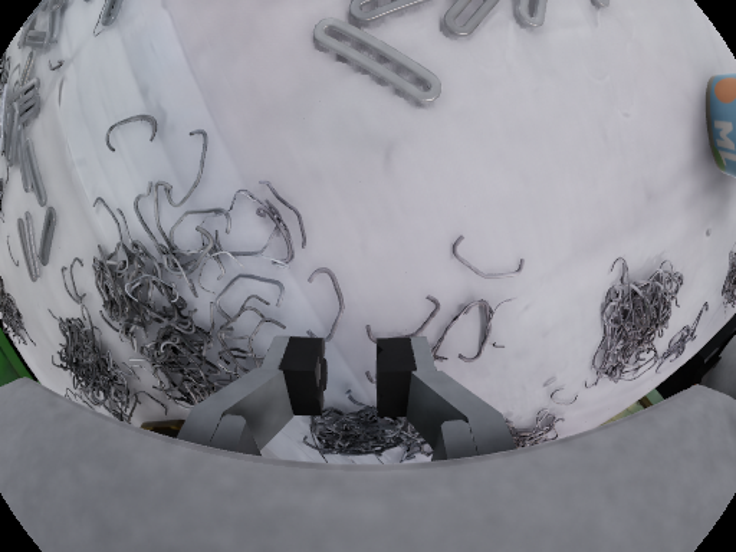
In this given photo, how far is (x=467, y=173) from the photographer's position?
117 mm

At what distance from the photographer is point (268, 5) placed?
0.09 meters

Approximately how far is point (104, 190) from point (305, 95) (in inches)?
5.14

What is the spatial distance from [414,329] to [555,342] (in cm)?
9.3

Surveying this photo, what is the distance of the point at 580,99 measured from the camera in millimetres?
98

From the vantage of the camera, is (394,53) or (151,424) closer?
(394,53)

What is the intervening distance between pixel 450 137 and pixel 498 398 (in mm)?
162

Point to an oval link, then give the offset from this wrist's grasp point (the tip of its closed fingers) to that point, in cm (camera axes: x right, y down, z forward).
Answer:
(364,63), offset (0.4, -10.7, 0.6)

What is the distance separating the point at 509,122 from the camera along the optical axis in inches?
4.20

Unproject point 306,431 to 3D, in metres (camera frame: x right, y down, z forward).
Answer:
(-0.044, 0.111, 0.187)

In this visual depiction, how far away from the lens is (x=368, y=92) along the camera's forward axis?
10.4 cm

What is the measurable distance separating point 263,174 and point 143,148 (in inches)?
2.88

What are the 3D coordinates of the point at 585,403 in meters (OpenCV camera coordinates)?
(0.181, 0.106, 0.181)

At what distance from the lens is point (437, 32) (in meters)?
0.09

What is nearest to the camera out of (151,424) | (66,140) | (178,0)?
(178,0)

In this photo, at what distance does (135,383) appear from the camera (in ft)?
0.59

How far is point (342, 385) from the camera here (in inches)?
6.54

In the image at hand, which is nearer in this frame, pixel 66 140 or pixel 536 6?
pixel 536 6
